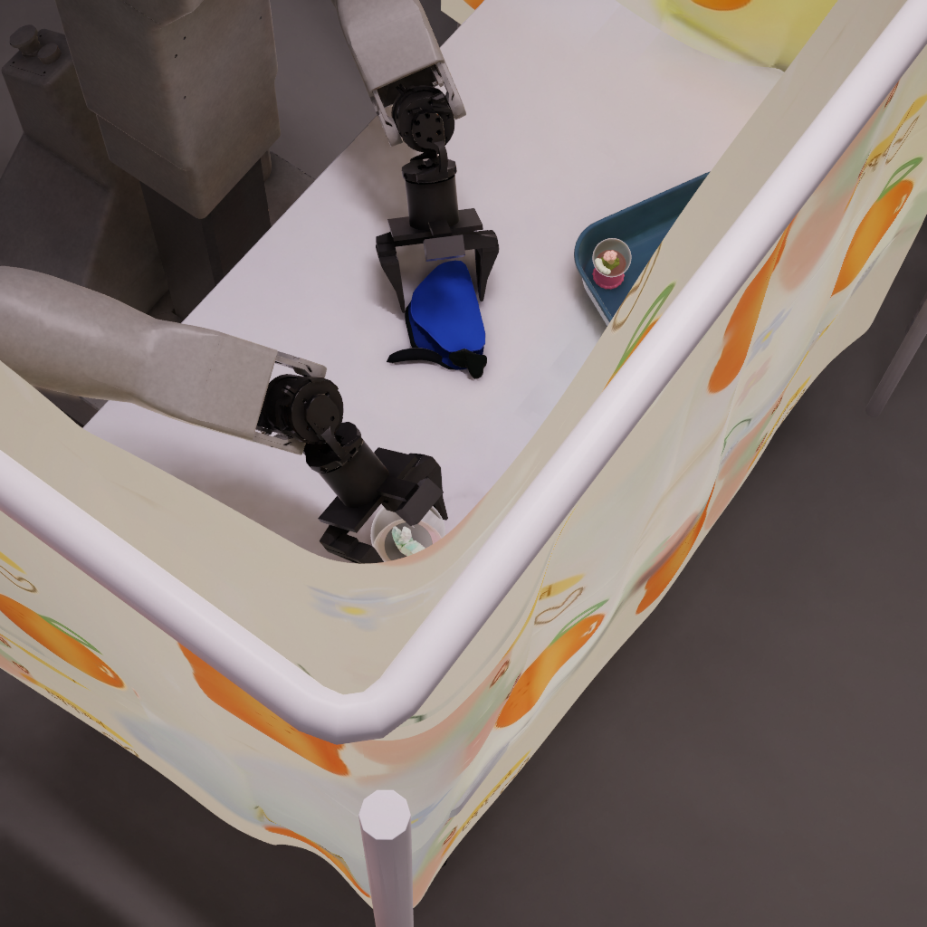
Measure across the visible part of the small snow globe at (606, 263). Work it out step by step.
True size ≈ 4.3 cm
Edges: (593, 263), (630, 264)
Apparent size = √((630 - 593)² + (264 - 263)²) = 37 px
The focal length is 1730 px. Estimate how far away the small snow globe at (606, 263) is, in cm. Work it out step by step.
Depth = focal length × true size / apparent size = 1730 × 4.3 / 37 = 201.1 cm
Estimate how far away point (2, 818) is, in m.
2.515
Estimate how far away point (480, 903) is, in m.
2.483
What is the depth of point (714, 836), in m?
2.529
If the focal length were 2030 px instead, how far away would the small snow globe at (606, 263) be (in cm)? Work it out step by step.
Depth = focal length × true size / apparent size = 2030 × 4.3 / 37 = 235.9 cm
